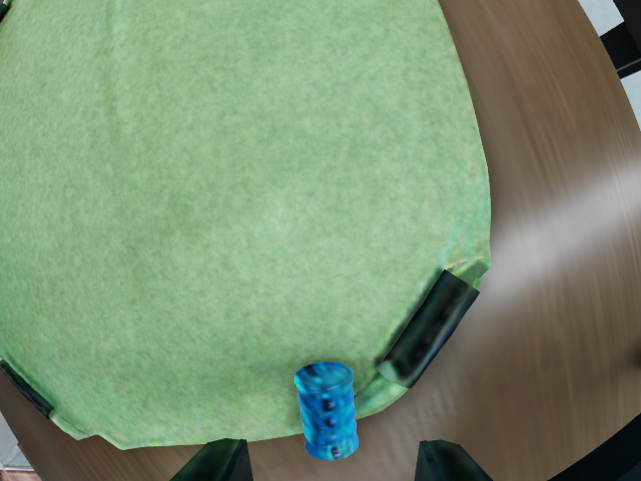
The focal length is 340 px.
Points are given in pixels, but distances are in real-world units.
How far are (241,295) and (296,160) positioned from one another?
0.188 ft

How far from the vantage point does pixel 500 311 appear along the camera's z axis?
13.2cm

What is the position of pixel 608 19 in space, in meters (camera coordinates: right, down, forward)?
(1.055, -0.811, 0.745)

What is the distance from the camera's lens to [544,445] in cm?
13.8

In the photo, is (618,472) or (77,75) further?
(618,472)

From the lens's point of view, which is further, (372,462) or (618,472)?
(618,472)

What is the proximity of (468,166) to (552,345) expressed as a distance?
0.314 ft

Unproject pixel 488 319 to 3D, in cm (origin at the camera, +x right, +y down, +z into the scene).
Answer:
(7.2, 3.5, 13.3)

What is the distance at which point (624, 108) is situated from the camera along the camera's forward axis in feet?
0.39

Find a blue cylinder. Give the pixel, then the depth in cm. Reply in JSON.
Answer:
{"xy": [323, 420], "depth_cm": 11.4}

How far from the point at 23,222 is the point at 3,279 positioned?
0.04 meters

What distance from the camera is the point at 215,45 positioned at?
125mm

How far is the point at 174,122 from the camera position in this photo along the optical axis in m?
0.13

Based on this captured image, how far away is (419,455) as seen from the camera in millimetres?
81

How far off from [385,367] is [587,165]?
5.15 inches

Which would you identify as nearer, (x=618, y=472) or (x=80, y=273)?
(x=80, y=273)

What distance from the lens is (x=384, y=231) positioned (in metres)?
0.13

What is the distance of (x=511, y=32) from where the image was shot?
0.392ft
